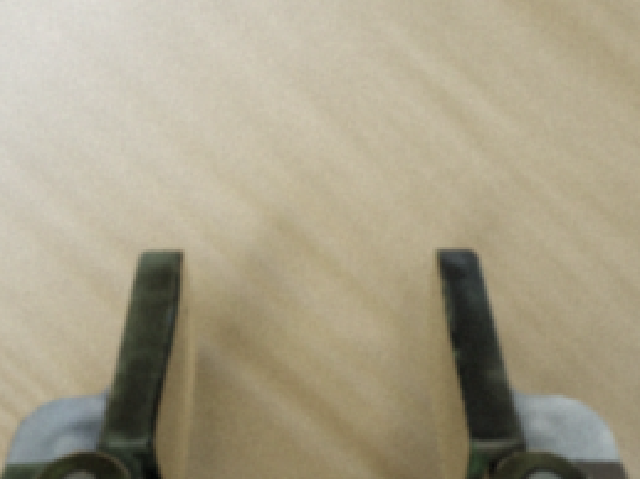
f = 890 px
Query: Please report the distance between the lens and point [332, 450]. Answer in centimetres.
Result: 22.0 cm
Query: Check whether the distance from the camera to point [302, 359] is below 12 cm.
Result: nope
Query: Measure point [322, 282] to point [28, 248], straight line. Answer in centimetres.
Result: 6.9 cm
